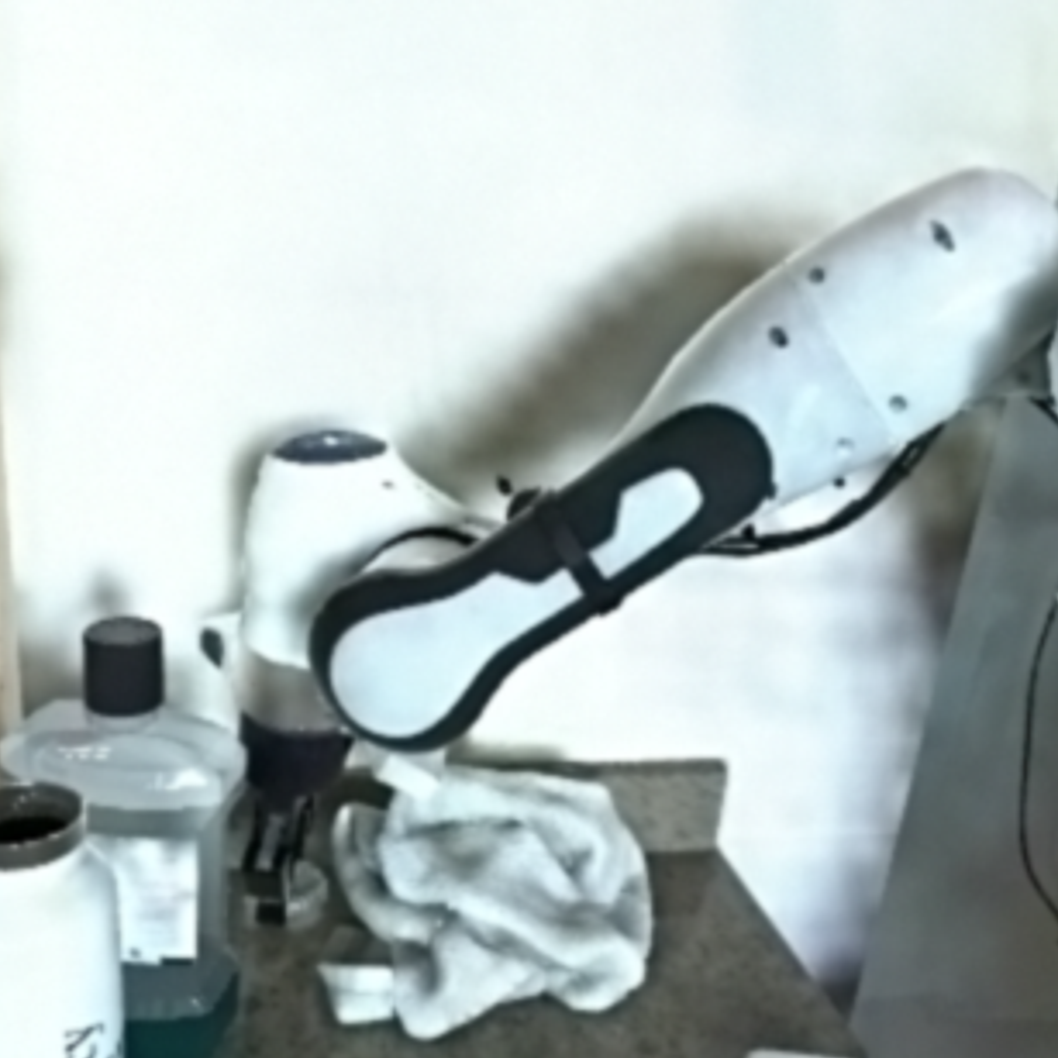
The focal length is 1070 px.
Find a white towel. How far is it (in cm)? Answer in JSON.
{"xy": [446, 908], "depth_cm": 69.0}
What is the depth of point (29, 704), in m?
0.77
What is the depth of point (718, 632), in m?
0.86
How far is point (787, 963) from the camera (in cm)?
77.9
